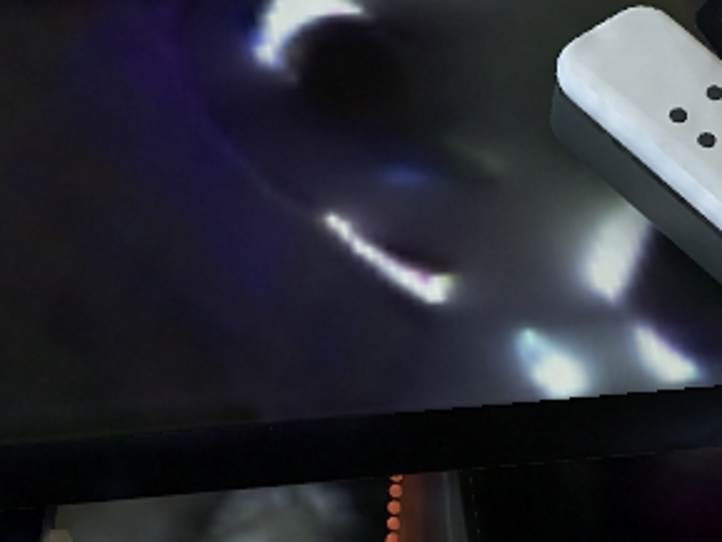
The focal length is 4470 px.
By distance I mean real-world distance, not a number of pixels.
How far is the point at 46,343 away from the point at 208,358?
0.124 feet

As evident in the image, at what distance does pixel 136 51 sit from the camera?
110.5 centimetres

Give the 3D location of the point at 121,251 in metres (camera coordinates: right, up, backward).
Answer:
(-0.057, 0.005, -1.062)

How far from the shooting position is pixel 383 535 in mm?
1760

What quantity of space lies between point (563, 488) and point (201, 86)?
18.66 inches

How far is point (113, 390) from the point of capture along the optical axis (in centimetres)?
103.4

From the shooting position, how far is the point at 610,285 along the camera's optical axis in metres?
1.06

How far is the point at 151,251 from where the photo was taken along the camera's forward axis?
1.06m

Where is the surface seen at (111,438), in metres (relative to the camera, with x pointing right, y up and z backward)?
(-0.057, -0.038, -1.026)

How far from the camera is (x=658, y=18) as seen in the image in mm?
1085

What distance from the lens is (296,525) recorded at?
1756 mm

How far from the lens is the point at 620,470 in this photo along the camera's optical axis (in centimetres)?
155.0

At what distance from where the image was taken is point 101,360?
103.9 centimetres

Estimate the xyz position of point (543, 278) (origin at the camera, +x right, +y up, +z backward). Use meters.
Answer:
(0.043, -0.002, -1.064)
